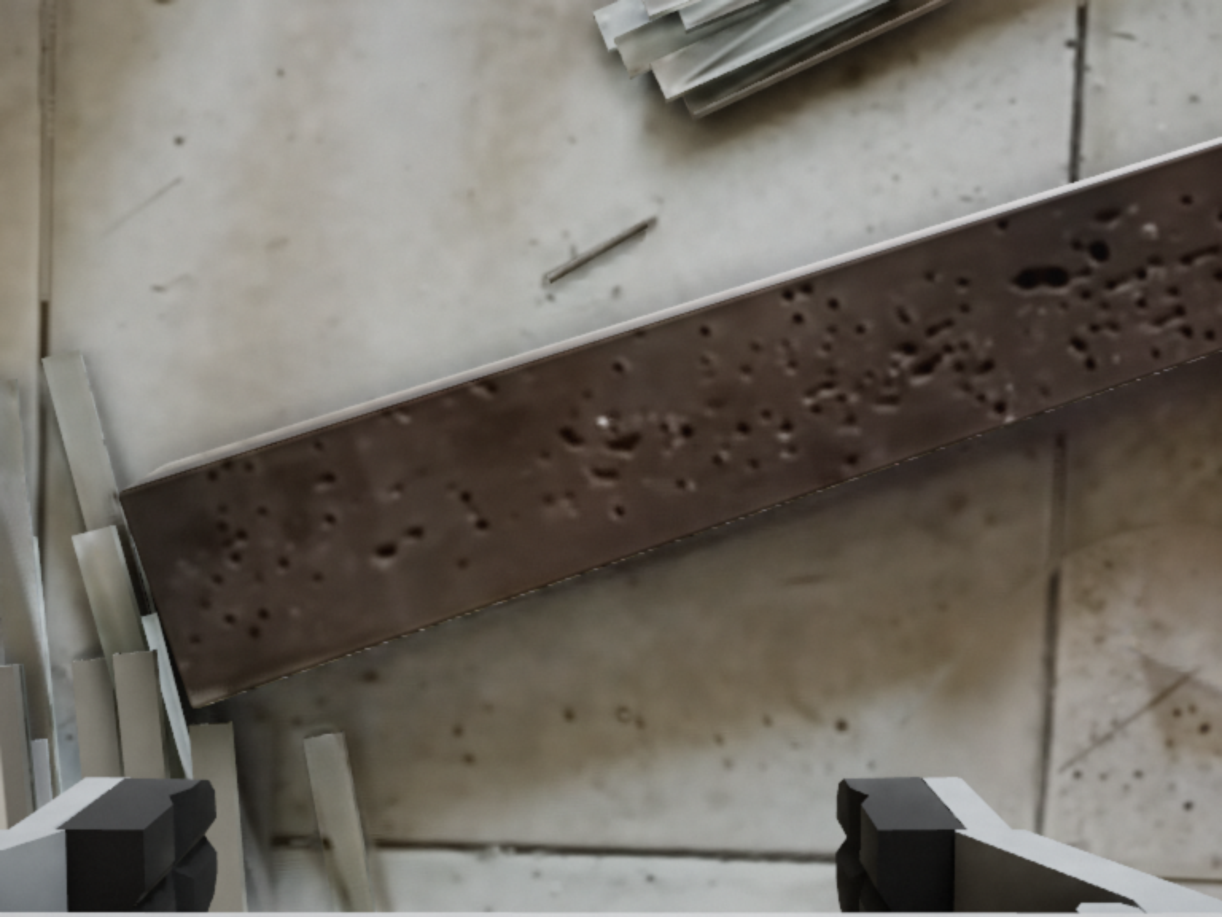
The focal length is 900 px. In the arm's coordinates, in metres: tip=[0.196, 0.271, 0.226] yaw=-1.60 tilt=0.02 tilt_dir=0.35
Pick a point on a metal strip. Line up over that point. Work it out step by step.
Metal strip: pixel (654, 37)
Going straight down, the gripper lands at: (578, 601)
Gap right in the picture ≈ 0.022 m
Gap up in the picture ≈ 0.165 m
Picture right, in the arm's axes = (cos(yaw), sin(yaw)) = (cos(-1.60), sin(-1.60)) = (-0.029, -1.000)
Picture up, in the arm's axes = (-sin(yaw), cos(yaw)) = (1.000, -0.029)
Move = gap right · picture right + gap up · picture up = 0.022 · (-0.029, -1.000) + 0.165 · (1.000, -0.029) = (0.164, -0.027) m
New position = tip + move = (0.196, 0.271) + (0.164, -0.027) = (0.360, 0.244) m
Length of the move = √(0.164² + (-0.027)²) = 0.166 m
Lined up already (within 0.02 m)? 0.166 ≥ 0.02, so no
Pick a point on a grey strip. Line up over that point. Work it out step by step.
Grey strip: pixel (346, 841)
Going straight down, the gripper lands at: (578, 601)
Gap right in the picture ≈ -0.069 m
Gap up in the picture ≈ -0.073 m
Picture right, in the arm's axes = (cos(yaw), sin(yaw)) = (cos(-1.60), sin(-1.60)) = (-0.029, -1.000)
Picture up, in the arm's axes = (-sin(yaw), cos(yaw)) = (1.000, -0.029)
Move = gap right · picture right + gap up · picture up = -0.069 · (-0.029, -1.000) + (-0.073) · (1.000, -0.029) = (-0.071, 0.071) m
New position = tip + move = (0.196, 0.271) + (-0.071, 0.071) = (0.125, 0.342) m
Length of the move = √((-0.071)² + 0.071²) = 0.100 m
Lined up already (within 0.02 m)? 0.100 ≥ 0.02, so no
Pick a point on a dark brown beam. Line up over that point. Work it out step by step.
Dark brown beam: pixel (274, 537)
Going straight down, the gripper lands at: (578, 601)
Gap right in the picture ≈ -0.080 m
Gap up in the picture ≈ 0.022 m
Picture right, in the arm's axes = (cos(yaw), sin(yaw)) = (cos(-1.60), sin(-1.60)) = (-0.029, -1.000)
Picture up, in the arm's axes = (-sin(yaw), cos(yaw)) = (1.000, -0.029)
Move = gap right · picture right + gap up · picture up = -0.080 · (-0.029, -1.000) + 0.022 · (1.000, -0.029) = (0.024, 0.079) m
New position = tip + move = (0.196, 0.271) + (0.024, 0.079) = (0.220, 0.350) m
Length of the move = √(0.024² + 0.079²) = 0.083 m
Lined up already (within 0.02 m)? 0.083 ≥ 0.02, so no
